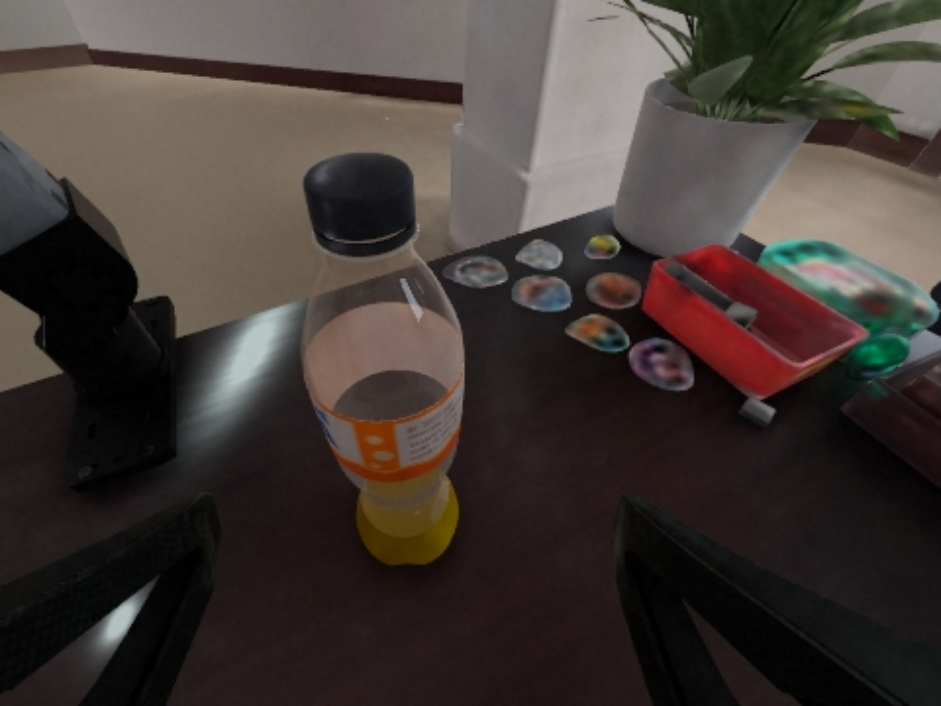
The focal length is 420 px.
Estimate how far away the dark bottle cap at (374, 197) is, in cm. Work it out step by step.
True size ≈ 2.7 cm
Endpoints: (306, 197), (415, 197)
Size in the image = 415 − 306 = 109 px
Distance = focal length × true size ÷ size in the image = 420 × 2.7 ÷ 109 = 10.4 cm
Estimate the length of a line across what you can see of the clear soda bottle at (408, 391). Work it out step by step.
True size ≈ 5.5 cm
Endpoints: (311, 400), (464, 386)
Size in the image = √((464 − 311)² + (400 − 386)²) = 154 px
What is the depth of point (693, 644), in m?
0.080
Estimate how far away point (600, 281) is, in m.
0.458
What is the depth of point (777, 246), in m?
0.415
